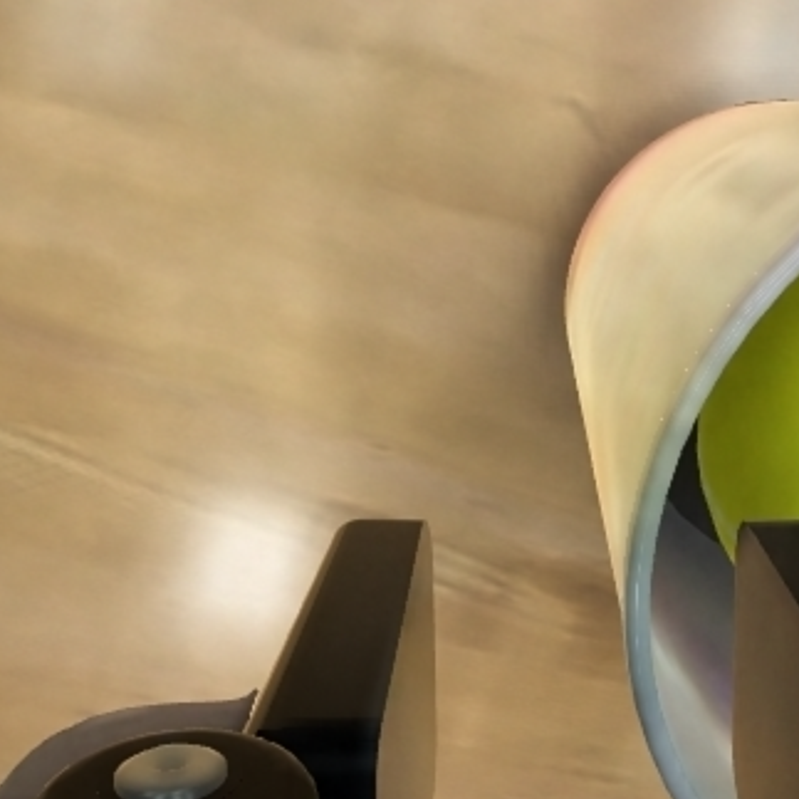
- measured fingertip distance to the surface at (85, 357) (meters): 0.163
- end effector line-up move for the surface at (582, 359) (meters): 0.005 to the right, 0.005 up
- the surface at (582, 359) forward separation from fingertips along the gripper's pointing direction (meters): 0.097
